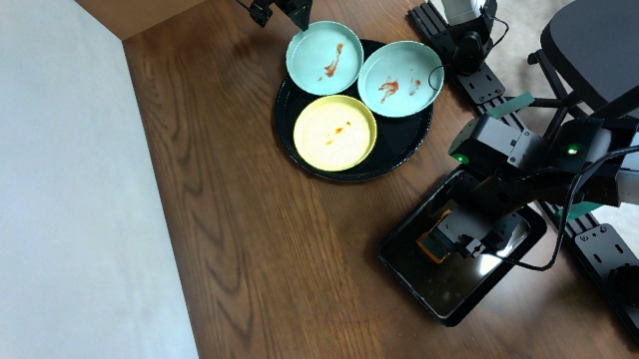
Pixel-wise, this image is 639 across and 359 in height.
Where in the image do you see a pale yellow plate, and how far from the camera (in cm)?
[332,125], 64.8 cm

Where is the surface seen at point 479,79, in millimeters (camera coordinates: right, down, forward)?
(345, -216, 601)

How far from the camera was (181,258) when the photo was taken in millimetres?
620

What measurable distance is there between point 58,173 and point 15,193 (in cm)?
8.0

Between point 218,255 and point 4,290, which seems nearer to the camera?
point 4,290

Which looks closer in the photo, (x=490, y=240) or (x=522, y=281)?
(x=490, y=240)

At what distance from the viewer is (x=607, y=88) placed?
0.84 m

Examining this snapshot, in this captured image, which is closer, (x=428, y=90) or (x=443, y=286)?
(x=443, y=286)

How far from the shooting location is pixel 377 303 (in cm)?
53.8

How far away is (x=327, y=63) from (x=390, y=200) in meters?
0.37

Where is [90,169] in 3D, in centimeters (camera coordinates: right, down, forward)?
(-41.6, -1.9, 50.6)

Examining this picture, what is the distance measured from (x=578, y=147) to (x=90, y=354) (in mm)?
622

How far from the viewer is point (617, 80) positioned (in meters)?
0.85

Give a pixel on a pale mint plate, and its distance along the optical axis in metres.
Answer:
(311, 60), 0.685 metres

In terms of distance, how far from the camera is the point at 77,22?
0.66 meters

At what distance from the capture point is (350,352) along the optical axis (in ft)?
1.71

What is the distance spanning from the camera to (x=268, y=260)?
0.59m

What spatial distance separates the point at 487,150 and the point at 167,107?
2.449 ft

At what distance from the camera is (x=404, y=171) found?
1.972 ft
